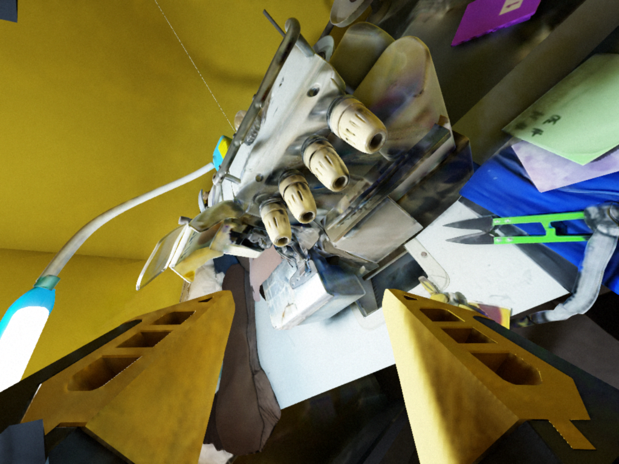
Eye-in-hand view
<question>Which is farther from the spot the photo was taken from, the grey knotted cord at 607,241 or the brown fabric strip at 243,428?</question>
<answer>brown fabric strip</answer>
<question>Which is farther from the spot the photo was taken from, the green paper sheet at 592,96 or the spot at 289,458?</question>
<answer>spot at 289,458</answer>
<question>Which is farther from the spot the photo was taken from, the spot at 85,113 or the blue gooseneck lamp at 28,308?</question>
<answer>spot at 85,113</answer>
<question>Which is farther from the spot the photo was taken from, the overlock sewing machine tension knob at 278,220 or the spot at 327,354?</question>
<answer>spot at 327,354</answer>
<question>Which is farther from the spot the photo was taken from, the spot at 8,257 or the spot at 210,435?</question>
<answer>spot at 8,257</answer>
